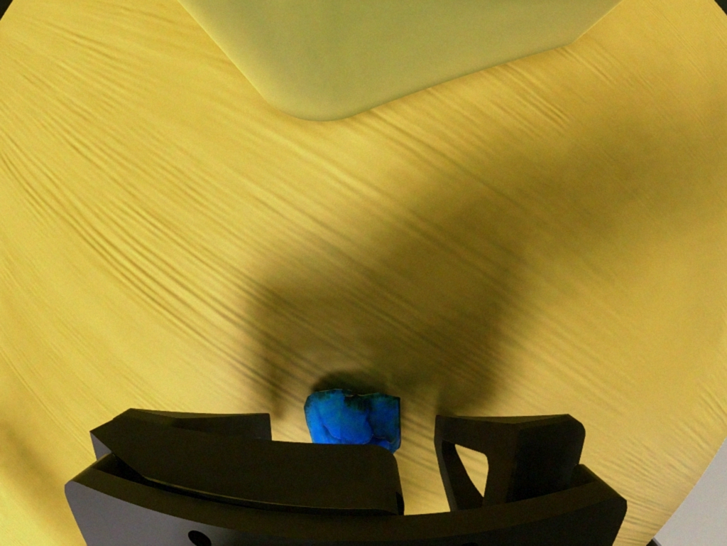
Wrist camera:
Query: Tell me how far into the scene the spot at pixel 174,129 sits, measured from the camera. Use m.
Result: 0.140 m.
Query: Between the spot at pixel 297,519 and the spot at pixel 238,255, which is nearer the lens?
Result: The spot at pixel 297,519.
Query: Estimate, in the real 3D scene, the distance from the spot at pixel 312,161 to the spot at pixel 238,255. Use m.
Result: 0.052 m.
